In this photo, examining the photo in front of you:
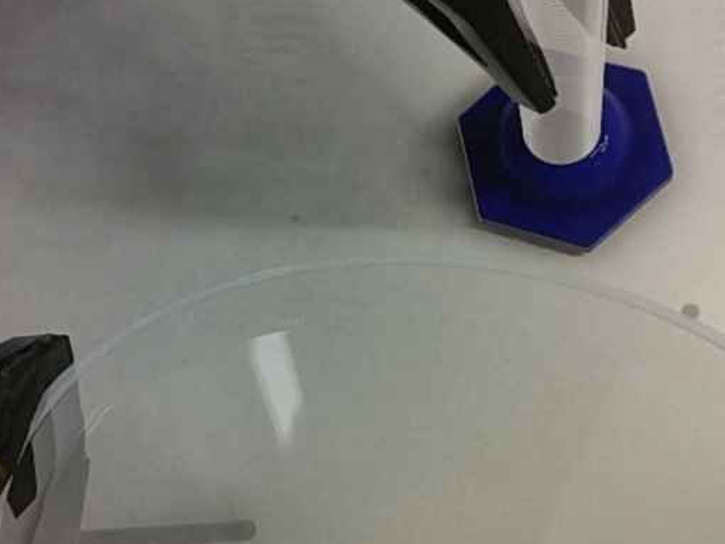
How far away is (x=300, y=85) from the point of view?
29.5cm

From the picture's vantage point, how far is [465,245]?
0.273 m

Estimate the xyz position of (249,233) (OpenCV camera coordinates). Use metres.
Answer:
(-0.033, -0.011, 0.288)

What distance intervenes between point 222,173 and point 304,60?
0.042 meters

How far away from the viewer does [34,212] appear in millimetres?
305

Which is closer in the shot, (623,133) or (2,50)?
(623,133)

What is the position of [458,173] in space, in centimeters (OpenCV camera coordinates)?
(2.7, -2.8, 27.8)

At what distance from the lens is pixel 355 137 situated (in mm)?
287

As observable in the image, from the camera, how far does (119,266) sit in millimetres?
295

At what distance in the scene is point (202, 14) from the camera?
30.7 centimetres

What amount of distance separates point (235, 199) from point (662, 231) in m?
0.120

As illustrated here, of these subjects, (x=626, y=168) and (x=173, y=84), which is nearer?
(x=626, y=168)

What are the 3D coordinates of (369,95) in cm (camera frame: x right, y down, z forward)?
(0.2, -5.2, 28.9)

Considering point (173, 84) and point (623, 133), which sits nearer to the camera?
point (623, 133)

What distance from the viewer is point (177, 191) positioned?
296 millimetres

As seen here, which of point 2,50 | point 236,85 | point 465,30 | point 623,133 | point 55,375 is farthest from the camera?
point 2,50

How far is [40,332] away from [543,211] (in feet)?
0.500

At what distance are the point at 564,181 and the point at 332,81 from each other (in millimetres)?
79

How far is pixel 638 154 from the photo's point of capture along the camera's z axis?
26.1 cm

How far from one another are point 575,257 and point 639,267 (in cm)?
1.6

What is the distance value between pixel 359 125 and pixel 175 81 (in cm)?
6.2

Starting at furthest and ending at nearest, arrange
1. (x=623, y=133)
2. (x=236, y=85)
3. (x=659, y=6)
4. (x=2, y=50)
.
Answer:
(x=2, y=50) → (x=236, y=85) → (x=659, y=6) → (x=623, y=133)

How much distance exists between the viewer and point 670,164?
259mm
